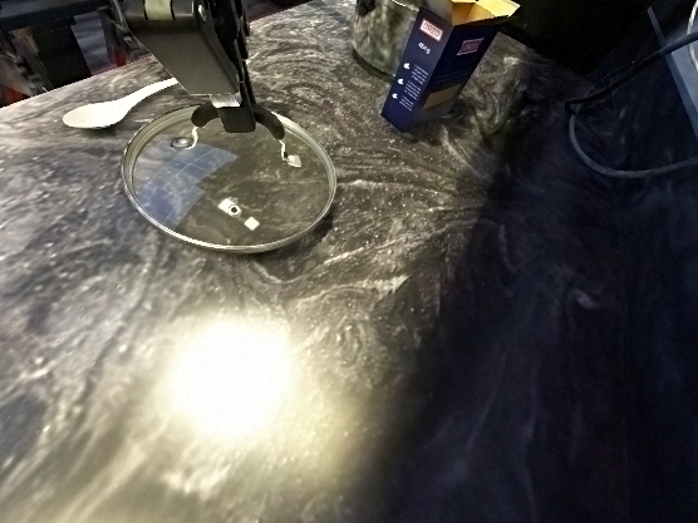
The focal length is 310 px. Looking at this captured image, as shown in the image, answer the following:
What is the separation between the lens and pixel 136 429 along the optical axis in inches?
7.42

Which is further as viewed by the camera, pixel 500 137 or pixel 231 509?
pixel 500 137

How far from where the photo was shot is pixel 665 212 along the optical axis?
33.4cm

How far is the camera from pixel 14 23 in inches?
18.47

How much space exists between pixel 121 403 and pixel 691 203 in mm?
518

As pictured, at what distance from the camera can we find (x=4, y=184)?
238mm

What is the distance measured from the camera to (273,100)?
1.182 feet

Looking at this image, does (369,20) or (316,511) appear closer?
(316,511)

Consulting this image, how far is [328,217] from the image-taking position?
0.294m

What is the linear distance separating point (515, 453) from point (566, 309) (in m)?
0.153

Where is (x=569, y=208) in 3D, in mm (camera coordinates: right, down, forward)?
(286, -71, 392)

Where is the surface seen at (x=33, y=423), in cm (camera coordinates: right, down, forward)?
(-16.8, 8.5, 18.0)

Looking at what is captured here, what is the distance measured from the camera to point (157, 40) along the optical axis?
12.1 centimetres

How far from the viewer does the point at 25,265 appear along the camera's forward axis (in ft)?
0.706

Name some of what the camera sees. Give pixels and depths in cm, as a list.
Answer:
- open food box (453, 15): 34.0 cm
- white cable (693, 58): 29.5 cm
- white spoon (98, 114): 28.8 cm
- clear pot lid (286, 187): 24.7 cm

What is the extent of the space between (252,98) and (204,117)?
1.43 inches

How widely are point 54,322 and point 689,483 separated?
0.412 m

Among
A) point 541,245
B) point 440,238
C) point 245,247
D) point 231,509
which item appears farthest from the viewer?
point 541,245
